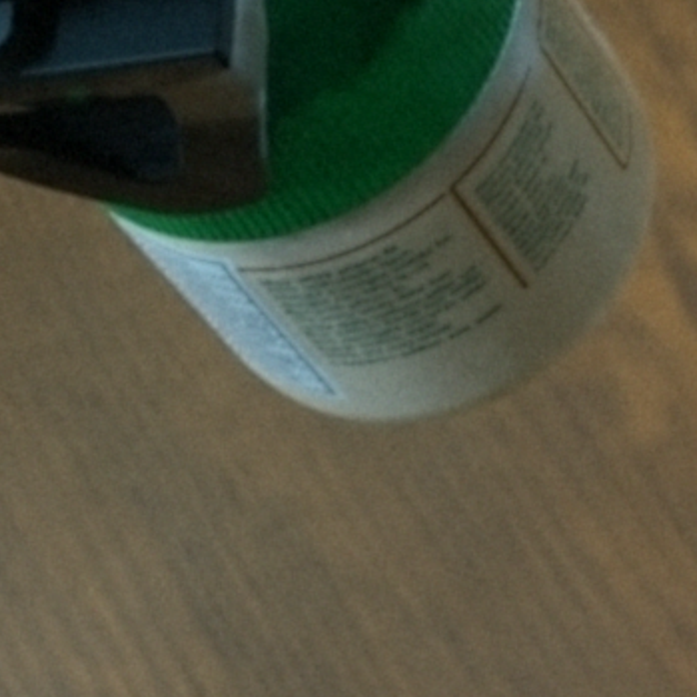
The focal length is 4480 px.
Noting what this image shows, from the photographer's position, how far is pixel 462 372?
1.961 feet

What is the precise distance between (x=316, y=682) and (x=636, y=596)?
5.2cm

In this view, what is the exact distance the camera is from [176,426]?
74.2 cm

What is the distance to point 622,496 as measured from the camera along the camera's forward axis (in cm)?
72.2

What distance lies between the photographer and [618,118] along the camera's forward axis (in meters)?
0.598

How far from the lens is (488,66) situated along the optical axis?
21.91 inches

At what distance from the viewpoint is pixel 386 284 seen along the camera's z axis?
57.5 cm

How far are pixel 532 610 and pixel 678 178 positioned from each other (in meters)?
0.083

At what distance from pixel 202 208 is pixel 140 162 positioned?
16 mm

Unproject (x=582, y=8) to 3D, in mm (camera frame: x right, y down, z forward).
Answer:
(31, -45, 595)

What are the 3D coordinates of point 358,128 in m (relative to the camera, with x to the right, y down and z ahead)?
(0.001, -0.027, 0.545)

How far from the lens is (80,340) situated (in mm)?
754

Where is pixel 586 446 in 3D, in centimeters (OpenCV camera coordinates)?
(3.8, 1.6, 72.8)

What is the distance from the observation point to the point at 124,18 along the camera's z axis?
1.558ft

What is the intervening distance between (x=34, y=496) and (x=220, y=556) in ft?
0.113

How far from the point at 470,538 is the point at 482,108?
0.171 meters

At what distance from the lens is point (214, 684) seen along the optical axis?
716 millimetres
